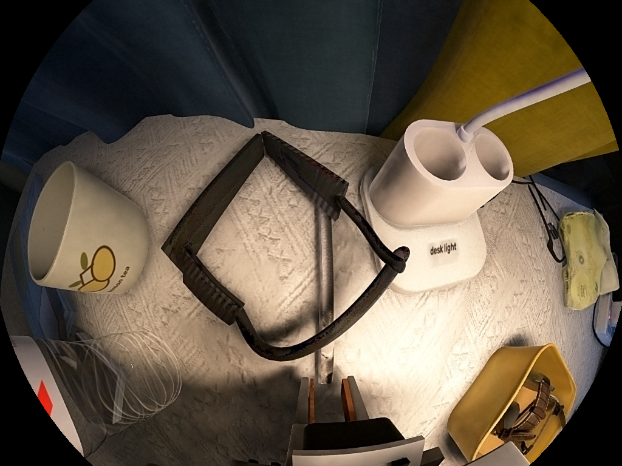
- the cream mug at 81,219 vs the yellow-green tissue pack at 560,230 closest: The cream mug.
- the pen at 327,245 vs the white desk lamp at 447,184 closest: The white desk lamp.
- pixel 353,451 vs pixel 419,224 closest: Pixel 353,451.
- pixel 108,272 vs pixel 140,235 closest: Pixel 108,272.
